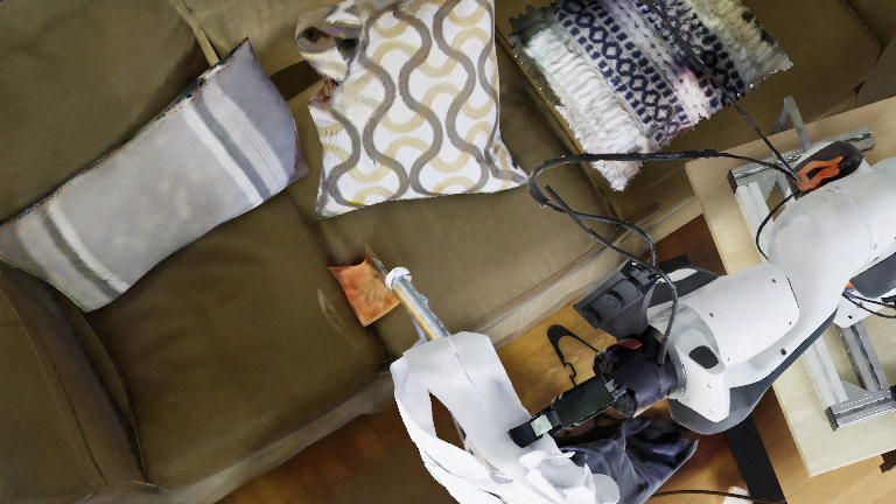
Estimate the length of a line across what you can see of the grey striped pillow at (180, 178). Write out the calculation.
Real span ≈ 60.3 cm
Opposite edges: (46, 281), (284, 99)
Span in the image = √((284 - 46)² + (281 - 99)²) = 300 px
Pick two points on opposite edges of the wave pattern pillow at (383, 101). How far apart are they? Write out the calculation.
Real span ≈ 38.8 cm
Opposite edges: (311, 113), (499, 84)
Span in the image = √((499 - 311)² + (113 - 84)²) = 190 px
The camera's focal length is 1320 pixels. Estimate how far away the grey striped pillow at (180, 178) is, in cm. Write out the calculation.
Depth = focal length × real span / span in the image = 1320 × 60.3 / 300 = 265.3 cm
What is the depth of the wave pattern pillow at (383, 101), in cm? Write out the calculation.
Depth = focal length × real span / span in the image = 1320 × 38.8 / 190 = 269.6 cm
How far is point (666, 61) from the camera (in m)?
2.690
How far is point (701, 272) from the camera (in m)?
1.433
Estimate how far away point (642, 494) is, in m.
2.674
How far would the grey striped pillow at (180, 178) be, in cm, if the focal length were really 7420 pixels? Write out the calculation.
Depth = focal length × real span / span in the image = 7420 × 60.3 / 300 = 1491.4 cm
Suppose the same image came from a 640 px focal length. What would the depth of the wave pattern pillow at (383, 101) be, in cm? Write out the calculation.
Depth = focal length × real span / span in the image = 640 × 38.8 / 190 = 130.7 cm
